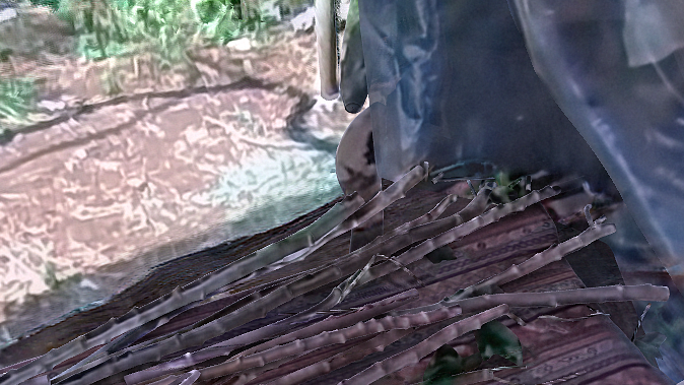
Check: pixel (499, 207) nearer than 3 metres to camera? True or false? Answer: True.
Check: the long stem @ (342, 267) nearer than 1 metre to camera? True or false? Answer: False.
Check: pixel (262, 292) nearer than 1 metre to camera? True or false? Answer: False.
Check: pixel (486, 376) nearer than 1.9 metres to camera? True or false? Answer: True.
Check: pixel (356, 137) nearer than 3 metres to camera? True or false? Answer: True.
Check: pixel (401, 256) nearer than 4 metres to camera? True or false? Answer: True.
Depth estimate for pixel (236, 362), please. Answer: 1.29 metres.
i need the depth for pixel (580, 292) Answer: 1.46 metres.
